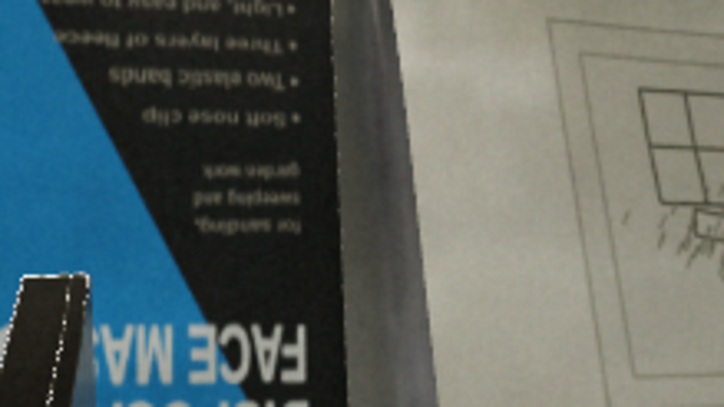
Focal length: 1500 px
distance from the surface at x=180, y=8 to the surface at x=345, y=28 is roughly 5.0 centimeters
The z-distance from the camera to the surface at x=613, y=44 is 27.7 centimeters.
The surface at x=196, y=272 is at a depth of 25.7 centimeters.
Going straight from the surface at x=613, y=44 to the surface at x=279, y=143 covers 6.4 centimeters.
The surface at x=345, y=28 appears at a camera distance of 30.0 centimeters.
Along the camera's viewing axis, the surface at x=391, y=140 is 28.3 centimeters out.
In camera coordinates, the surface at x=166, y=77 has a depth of 25.6 centimeters.
